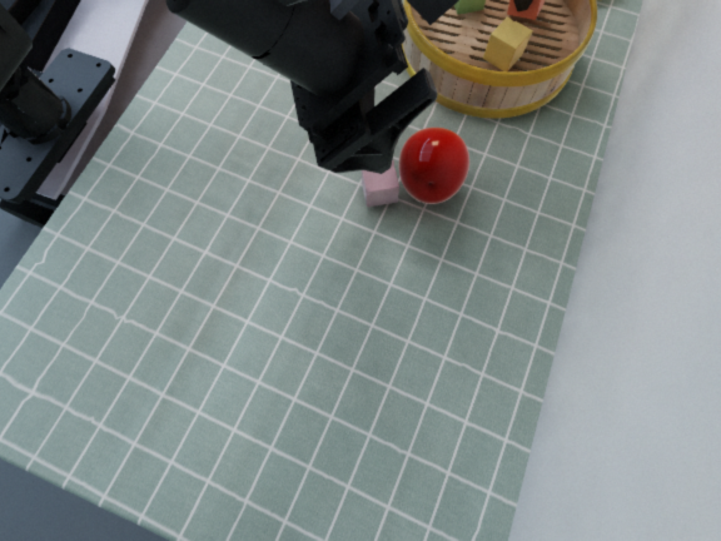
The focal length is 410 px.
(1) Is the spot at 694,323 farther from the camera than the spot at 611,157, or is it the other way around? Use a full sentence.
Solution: Of the spot at 694,323 and the spot at 611,157, the one farther from the camera is the spot at 611,157.
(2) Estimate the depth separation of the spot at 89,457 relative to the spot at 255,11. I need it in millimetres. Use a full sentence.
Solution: The distance from the camera to the spot at 89,457 minus the distance to the spot at 255,11 comes out to 165 mm.
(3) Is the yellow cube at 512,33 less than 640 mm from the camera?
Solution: yes
